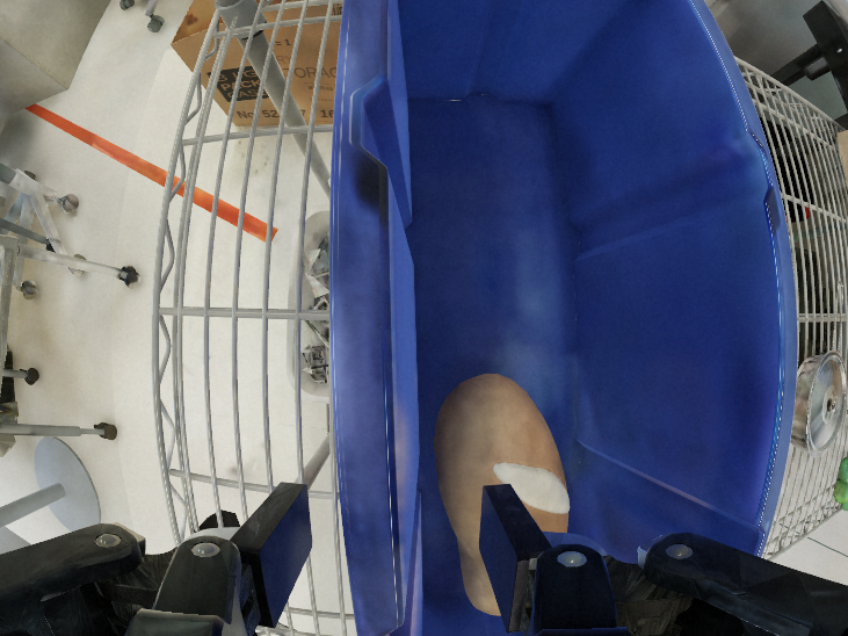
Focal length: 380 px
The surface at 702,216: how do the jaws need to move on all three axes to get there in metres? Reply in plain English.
About 0.112 meters to the right, 0.092 meters up and 0.006 meters forward.
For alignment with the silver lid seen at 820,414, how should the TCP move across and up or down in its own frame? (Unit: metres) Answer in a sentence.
The sideways and vertical offset from the gripper's axis to the silver lid seen at 820,414 is 0.365 meters to the right and 0.032 meters down.
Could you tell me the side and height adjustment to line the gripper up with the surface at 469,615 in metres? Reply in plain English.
0.041 meters to the right and 0.124 meters down to line up with the surface at 469,615.
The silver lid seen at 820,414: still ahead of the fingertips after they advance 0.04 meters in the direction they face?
Yes
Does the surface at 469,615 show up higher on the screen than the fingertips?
No.
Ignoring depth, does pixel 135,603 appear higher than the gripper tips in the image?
No.
